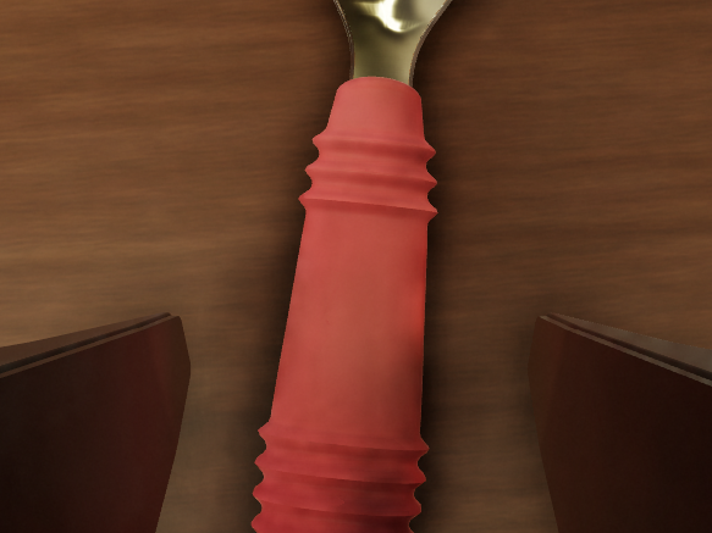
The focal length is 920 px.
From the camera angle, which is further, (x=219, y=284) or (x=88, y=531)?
(x=219, y=284)

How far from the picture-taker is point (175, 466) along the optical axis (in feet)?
0.46

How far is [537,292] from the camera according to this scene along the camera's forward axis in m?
0.14

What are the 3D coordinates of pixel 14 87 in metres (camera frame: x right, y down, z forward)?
(-0.051, -0.027, 0.137)

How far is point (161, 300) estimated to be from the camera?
138mm

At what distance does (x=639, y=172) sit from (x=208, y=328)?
6.8 cm

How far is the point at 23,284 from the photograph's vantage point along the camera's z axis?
0.454 feet

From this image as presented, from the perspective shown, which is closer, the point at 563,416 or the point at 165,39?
the point at 563,416

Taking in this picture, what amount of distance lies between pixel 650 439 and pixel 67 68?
0.10 meters

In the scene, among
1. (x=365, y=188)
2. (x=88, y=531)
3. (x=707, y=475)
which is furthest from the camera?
(x=365, y=188)

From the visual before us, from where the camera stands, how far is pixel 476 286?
13.7 cm

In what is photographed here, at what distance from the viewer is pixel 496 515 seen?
138 millimetres

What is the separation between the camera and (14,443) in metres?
0.07

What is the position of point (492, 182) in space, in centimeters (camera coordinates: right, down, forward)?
(2.0, -1.3, 13.6)

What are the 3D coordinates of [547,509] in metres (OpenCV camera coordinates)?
(0.029, 0.036, 0.137)

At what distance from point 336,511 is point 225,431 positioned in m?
0.02

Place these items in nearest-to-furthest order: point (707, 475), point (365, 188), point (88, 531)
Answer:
point (707, 475), point (88, 531), point (365, 188)

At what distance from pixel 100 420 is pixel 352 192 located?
5.2cm

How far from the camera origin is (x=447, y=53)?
13.5 cm

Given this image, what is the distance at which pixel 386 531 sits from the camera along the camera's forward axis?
0.409 ft

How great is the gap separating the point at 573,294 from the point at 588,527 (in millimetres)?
45

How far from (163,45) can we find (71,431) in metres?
0.07

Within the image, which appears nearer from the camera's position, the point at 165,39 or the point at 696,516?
the point at 696,516
